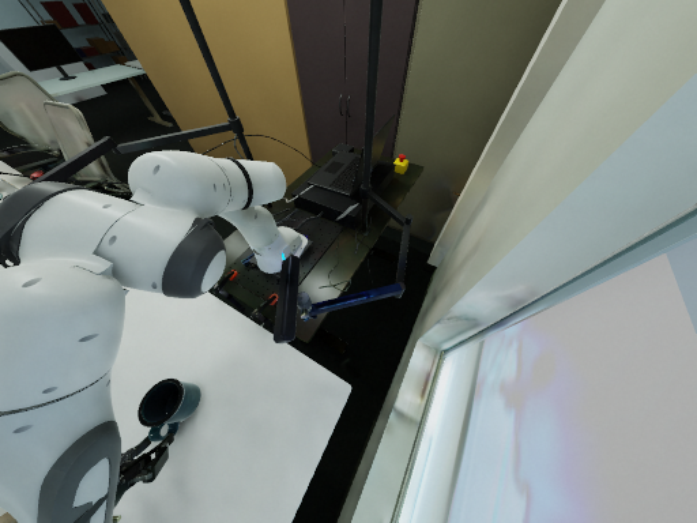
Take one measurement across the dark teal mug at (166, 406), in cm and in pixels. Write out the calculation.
True size ~ 12.3 cm
Opposite edges: (147, 391), (183, 420)
Size in the image = sqrt((183 - 147)**2 + (420 - 391)**2) = 46 px
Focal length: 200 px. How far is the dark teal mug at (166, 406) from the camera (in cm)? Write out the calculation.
Distance from the camera = focal length * true size / size in the image = 200 * 12.3 / 46 = 53.5 cm
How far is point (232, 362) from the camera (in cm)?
65.9
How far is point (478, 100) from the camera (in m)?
1.10
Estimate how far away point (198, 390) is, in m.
0.60
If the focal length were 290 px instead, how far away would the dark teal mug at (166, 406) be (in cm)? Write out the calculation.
Distance from the camera = focal length * true size / size in the image = 290 * 12.3 / 46 = 77.5 cm
